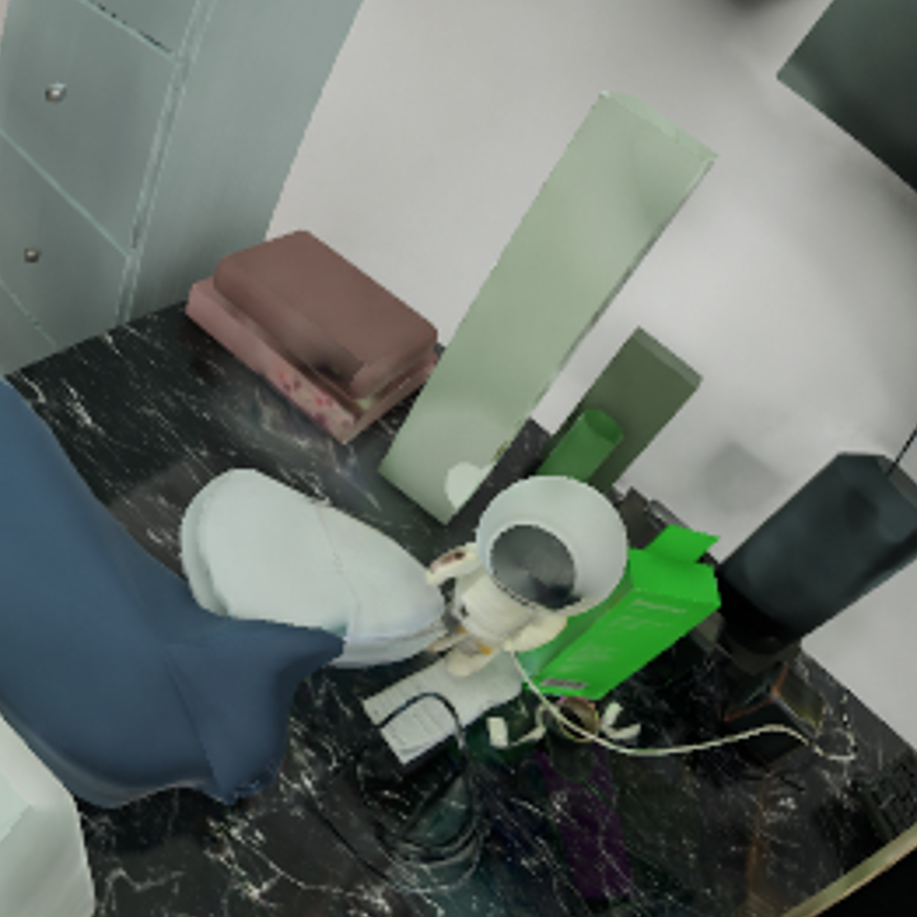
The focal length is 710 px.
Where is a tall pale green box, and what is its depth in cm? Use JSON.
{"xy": [607, 180], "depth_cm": 43.2}
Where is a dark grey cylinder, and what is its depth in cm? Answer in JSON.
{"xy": [831, 540], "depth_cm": 60.7}
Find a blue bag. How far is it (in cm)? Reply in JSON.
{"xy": [159, 691], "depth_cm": 31.5}
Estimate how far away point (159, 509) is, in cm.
49.8
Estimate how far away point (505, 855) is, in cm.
45.8
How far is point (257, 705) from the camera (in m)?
0.361
